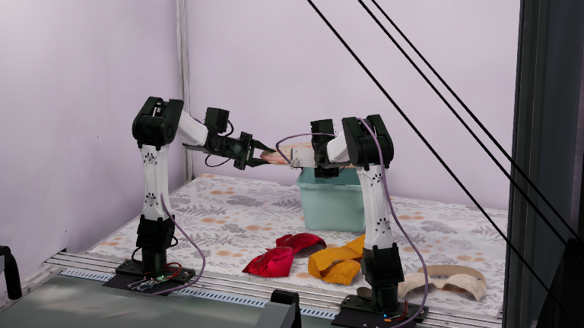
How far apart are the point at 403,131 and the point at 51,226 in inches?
42.56

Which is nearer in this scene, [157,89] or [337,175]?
[337,175]

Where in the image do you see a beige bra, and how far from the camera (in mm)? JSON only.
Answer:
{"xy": [471, 284], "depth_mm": 2555}

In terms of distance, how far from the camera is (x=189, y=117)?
8.976 feet

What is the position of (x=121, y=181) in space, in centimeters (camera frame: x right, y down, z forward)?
(-50.3, 5.3, 313.3)

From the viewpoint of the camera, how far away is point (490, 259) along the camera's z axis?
2791 millimetres

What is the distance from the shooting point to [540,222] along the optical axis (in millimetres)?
2463

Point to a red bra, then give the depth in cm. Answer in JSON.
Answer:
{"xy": [262, 266], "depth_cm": 270.7}

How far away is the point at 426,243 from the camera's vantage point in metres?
2.899

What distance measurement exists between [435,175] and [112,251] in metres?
1.000

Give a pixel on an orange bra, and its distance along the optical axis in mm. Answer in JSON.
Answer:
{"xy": [352, 263], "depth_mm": 2676}

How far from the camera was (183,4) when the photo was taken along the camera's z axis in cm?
332.0

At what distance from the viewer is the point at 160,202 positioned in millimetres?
2653

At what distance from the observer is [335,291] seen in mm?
2616

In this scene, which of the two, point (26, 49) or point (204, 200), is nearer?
point (26, 49)

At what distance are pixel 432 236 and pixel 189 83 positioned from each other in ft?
3.195

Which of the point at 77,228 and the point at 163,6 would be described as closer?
the point at 77,228

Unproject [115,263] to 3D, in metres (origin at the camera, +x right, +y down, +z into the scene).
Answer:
(-0.467, 0.262, 2.804)

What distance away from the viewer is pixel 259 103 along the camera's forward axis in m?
3.358

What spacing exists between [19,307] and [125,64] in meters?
0.854
